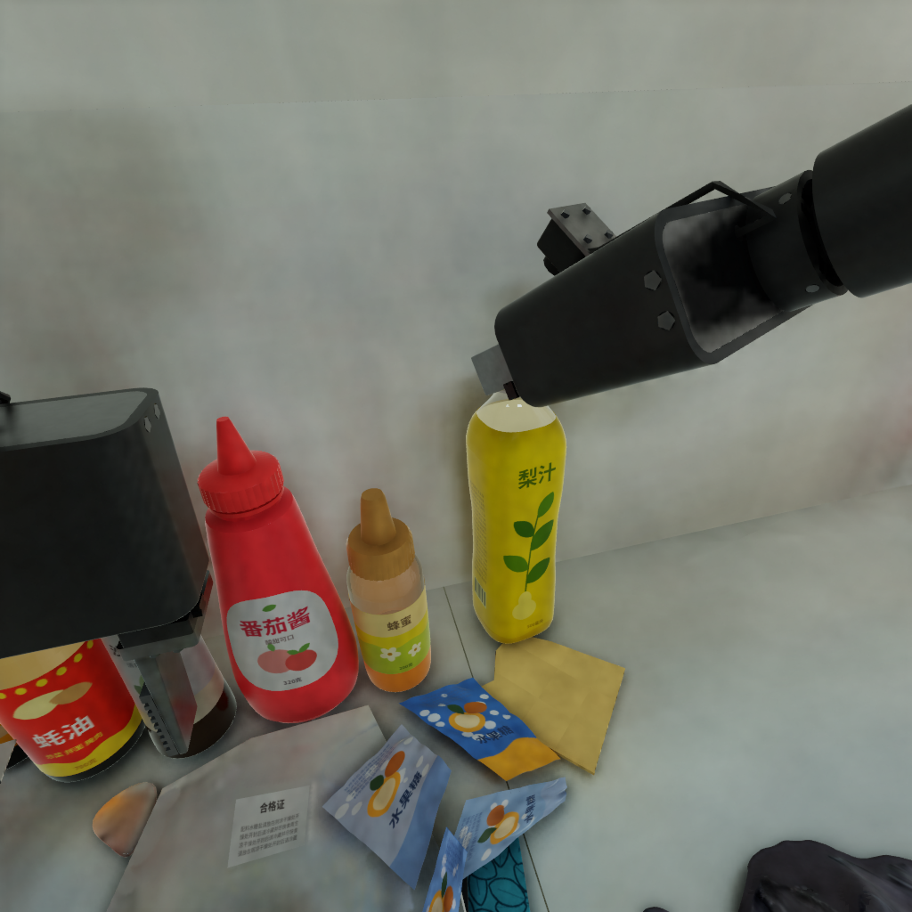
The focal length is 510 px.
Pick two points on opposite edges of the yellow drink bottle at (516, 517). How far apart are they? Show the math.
Physical size: about 5.8 cm
Endpoints: (472, 517), (558, 517)
Size in pixels = 558 - 472 = 86 px
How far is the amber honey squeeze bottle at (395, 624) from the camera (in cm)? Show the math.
Physical size: about 4.6 cm
Endpoints: (357, 632), (428, 619)
Size in pixels = sqrt((428 - 357)^2 + (632 - 619)^2) = 72 px
Depth = focal length * physical size / size in pixels = 510 * 4.6 / 72 = 32.6 cm
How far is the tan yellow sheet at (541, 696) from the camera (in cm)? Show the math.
Physical size: about 7.7 cm
Endpoints: (494, 680), (609, 721)
Size in pixels = sqrt((609 - 494)^2 + (721 - 680)^2) = 122 px
Depth = focal length * physical size / size in pixels = 510 * 7.7 / 122 = 32.2 cm
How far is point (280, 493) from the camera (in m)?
0.270
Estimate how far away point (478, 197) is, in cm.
29.0
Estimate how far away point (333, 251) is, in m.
0.285
